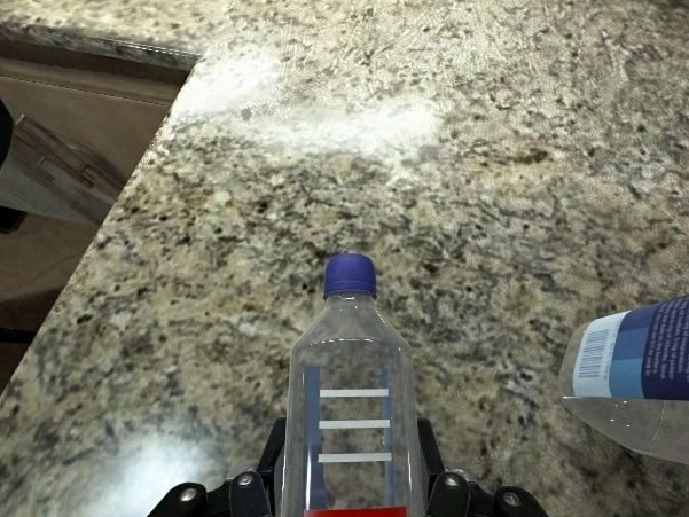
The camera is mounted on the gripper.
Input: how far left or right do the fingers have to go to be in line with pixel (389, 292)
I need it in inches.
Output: Right 1.0 inches
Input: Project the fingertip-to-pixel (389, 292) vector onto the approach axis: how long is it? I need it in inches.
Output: 2.2 inches
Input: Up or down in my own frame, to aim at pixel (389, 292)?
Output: Up
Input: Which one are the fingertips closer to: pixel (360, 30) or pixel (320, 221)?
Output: Pixel (320, 221)
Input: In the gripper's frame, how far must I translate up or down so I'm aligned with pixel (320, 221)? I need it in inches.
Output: Up 4.2 inches
